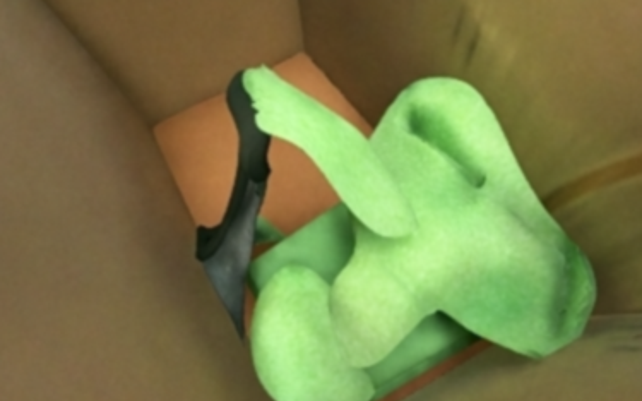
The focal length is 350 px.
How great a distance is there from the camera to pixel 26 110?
0.094 meters

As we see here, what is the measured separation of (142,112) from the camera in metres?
0.229

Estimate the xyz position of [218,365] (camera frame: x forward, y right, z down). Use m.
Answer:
(0.119, -0.035, 0.057)

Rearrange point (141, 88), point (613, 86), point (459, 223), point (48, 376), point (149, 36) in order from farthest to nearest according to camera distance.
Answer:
point (141, 88), point (149, 36), point (459, 223), point (613, 86), point (48, 376)

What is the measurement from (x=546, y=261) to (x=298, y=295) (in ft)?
0.278

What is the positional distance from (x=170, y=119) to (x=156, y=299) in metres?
0.172

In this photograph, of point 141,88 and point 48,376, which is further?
point 141,88

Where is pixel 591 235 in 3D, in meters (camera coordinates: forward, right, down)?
(0.102, 0.081, 0.011)

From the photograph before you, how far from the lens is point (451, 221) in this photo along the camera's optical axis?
10.9 cm

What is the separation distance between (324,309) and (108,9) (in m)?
0.179

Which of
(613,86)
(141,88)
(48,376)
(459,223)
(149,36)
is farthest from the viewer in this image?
(141,88)

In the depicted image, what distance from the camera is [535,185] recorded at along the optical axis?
0.381ft

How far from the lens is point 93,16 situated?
17.5 centimetres

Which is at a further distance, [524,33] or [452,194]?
[452,194]

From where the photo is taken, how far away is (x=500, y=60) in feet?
0.345

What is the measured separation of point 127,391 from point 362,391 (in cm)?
8.0

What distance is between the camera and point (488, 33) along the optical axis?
10.4cm

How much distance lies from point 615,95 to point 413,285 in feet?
0.228

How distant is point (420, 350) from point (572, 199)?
0.234ft

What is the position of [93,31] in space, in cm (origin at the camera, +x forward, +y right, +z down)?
(18.0, -11.5, -8.5)

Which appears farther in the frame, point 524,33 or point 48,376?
point 524,33

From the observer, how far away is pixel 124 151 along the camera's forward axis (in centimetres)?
15.4

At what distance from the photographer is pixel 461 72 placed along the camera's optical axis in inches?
4.85
